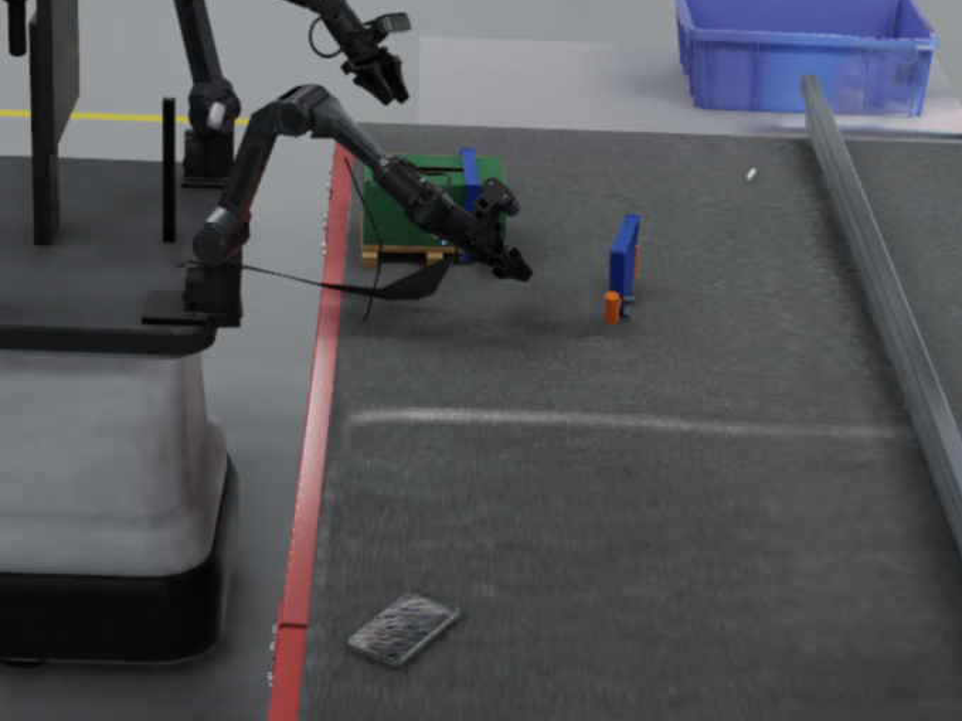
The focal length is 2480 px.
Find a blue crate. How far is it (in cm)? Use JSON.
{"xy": [755, 41], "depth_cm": 518.3}
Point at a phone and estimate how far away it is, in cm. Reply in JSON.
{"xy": [422, 614], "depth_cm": 319.4}
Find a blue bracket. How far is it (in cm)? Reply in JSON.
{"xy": [628, 268], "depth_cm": 417.0}
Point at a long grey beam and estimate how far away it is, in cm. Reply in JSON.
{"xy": [934, 411], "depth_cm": 366.1}
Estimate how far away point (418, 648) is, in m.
3.12
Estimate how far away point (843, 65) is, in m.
5.23
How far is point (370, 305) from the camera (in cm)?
402.4
